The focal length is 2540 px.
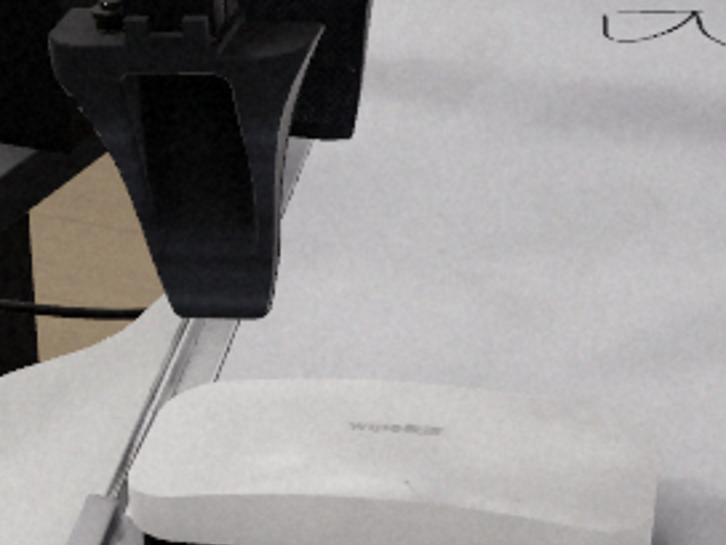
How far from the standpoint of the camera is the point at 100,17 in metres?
0.529

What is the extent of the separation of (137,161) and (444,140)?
339mm

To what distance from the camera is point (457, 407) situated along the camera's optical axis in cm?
64.3

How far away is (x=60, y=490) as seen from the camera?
697mm

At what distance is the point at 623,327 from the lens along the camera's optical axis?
0.747 m

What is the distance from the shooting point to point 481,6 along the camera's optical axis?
99.4 centimetres

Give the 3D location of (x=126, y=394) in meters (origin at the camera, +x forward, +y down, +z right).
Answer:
(0.746, 0.036, -0.069)

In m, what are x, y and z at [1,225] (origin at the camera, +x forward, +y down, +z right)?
(0.970, -0.018, -0.138)

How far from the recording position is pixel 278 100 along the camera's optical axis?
52.6 centimetres

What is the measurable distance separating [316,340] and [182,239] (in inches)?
7.41

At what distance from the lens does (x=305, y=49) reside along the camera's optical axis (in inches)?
20.58

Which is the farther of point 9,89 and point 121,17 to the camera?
point 9,89

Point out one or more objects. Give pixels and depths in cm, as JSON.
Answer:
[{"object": "white eraser", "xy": [310, 444], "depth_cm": 62.6}]

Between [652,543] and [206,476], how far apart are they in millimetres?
114

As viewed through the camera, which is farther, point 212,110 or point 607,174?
point 607,174

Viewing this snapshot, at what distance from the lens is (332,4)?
648 millimetres

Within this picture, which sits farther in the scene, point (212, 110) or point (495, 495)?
point (495, 495)

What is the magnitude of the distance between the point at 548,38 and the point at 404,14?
0.202ft
